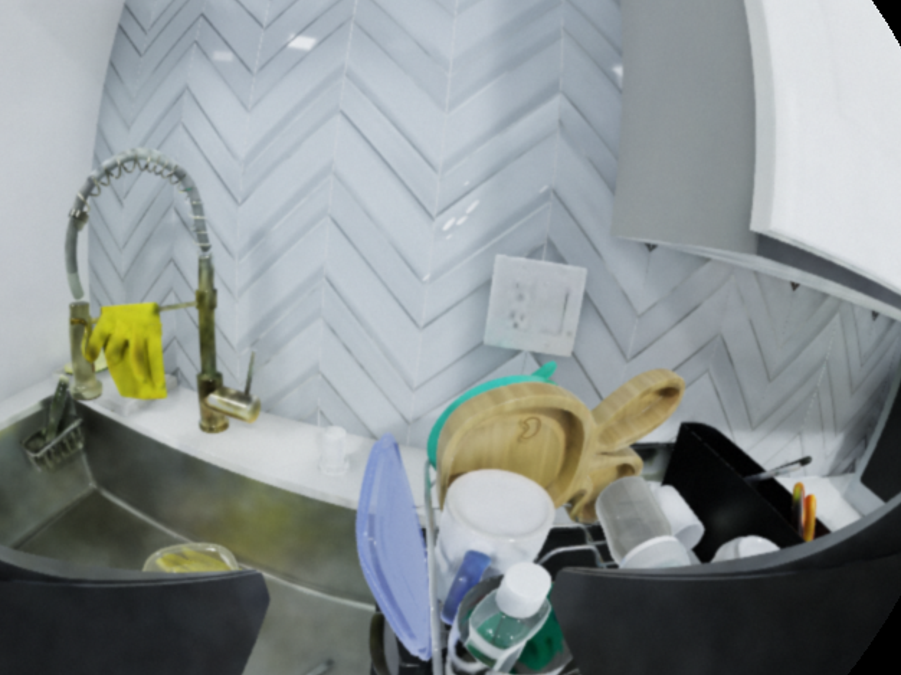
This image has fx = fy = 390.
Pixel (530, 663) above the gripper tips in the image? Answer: No.
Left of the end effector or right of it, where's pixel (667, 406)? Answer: That's right.
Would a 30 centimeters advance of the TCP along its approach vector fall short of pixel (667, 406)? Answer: no
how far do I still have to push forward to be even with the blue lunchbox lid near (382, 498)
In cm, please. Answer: Approx. 11.0 centimeters.
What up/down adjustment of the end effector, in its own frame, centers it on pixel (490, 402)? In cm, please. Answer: The up/down offset of pixel (490, 402) from the tool axis, in the gripper's frame, is 2.7 centimeters down.
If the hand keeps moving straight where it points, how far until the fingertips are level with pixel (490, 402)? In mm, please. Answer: That'd be 186 millimeters.
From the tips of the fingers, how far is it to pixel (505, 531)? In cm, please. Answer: Around 18.0 centimeters, I'd say.
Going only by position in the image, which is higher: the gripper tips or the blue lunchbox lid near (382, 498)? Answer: The blue lunchbox lid near (382, 498) is higher in the image.
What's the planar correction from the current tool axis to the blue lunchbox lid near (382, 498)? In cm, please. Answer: It's 1.4 centimeters to the left and 5.2 centimeters down.
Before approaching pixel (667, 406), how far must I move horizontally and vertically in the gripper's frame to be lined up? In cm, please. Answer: The in-plane displacement from the gripper axis to pixel (667, 406) amounts to 25.0 centimeters to the right and 6.0 centimeters down.
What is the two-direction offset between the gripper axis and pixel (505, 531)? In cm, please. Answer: The sideways and vertical offset from the gripper's axis to pixel (505, 531) is 6.6 centimeters to the right and 10.1 centimeters down.
